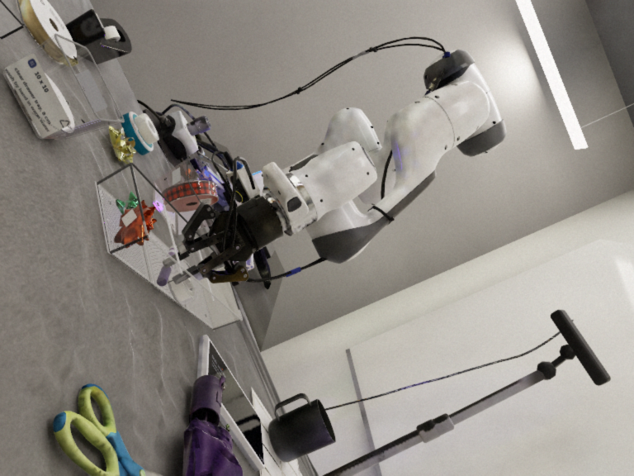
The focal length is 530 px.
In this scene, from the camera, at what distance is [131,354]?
0.580 m

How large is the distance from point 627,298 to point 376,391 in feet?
2.783

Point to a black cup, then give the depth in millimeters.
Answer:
(296,429), 936 millimeters

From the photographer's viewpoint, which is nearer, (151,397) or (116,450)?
(116,450)

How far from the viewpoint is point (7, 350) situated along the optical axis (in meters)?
0.399

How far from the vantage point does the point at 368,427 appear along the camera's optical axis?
1.569 metres

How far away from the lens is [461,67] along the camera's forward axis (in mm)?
1007

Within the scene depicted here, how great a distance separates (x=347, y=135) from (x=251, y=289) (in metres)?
0.482

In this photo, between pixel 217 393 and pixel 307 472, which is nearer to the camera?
pixel 217 393

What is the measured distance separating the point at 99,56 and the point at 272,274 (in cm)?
113.1

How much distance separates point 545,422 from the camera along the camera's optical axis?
1223 mm

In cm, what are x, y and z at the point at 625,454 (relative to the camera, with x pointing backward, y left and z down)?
(-101.8, -59.3, 41.7)

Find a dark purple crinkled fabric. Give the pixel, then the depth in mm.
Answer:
(213, 453), 556 mm

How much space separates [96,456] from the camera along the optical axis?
1.467ft

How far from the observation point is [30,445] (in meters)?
0.378

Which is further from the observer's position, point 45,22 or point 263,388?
point 263,388

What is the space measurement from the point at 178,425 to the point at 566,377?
110.5 cm

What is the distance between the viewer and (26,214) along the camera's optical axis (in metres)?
0.509

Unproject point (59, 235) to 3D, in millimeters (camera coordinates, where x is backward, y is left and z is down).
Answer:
(-553, 268, -2)
